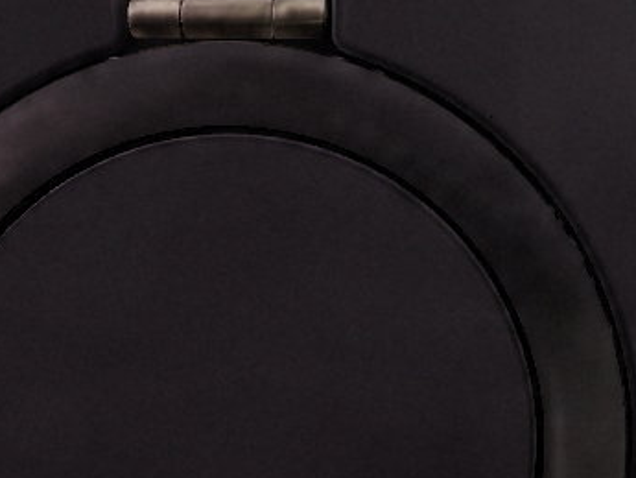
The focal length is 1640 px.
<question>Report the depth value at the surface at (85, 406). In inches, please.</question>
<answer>4.5 inches or so.</answer>
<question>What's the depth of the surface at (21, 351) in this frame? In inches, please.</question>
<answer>Somewhere near 4.5 inches.</answer>
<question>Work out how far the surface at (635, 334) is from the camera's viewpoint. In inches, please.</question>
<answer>It's roughly 4.4 inches from the lens.</answer>
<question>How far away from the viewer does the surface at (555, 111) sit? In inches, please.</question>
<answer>I'd say 4.4 inches.</answer>
